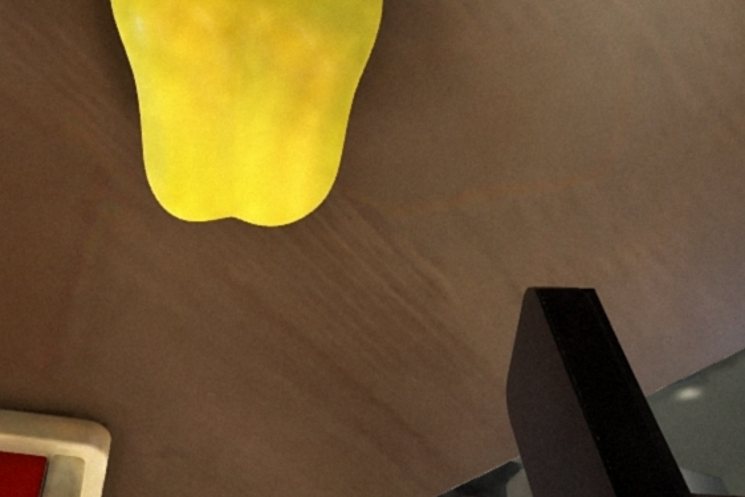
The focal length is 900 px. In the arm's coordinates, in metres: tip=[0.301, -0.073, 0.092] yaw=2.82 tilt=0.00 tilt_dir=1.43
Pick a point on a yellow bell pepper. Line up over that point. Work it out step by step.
Yellow bell pepper: at (219, 21)
Spot straight below the gripper: (241, 132)
Gap right in the image ≈ -0.004 m
Gap up in the image ≈ 0.021 m
Image right, in the arm's axes = (cos(yaw), sin(yaw)) = (cos(2.82), sin(2.82)) = (-0.949, 0.316)
Image up, in the arm's axes = (-sin(yaw), cos(yaw)) = (-0.316, -0.949)
Move = gap right · image right + gap up · image up = -0.004 · (-0.949, 0.316) + 0.021 · (-0.316, -0.949) = (-0.003, -0.021) m
Goal = tip + move = (0.301, -0.073) + (-0.003, -0.021) = (0.298, -0.094) m
Distance to move = √((-0.003)² + (-0.021)²) = 0.021 m
Already lined up (within 0.02 m)? 0.021 ≥ 0.02, so no
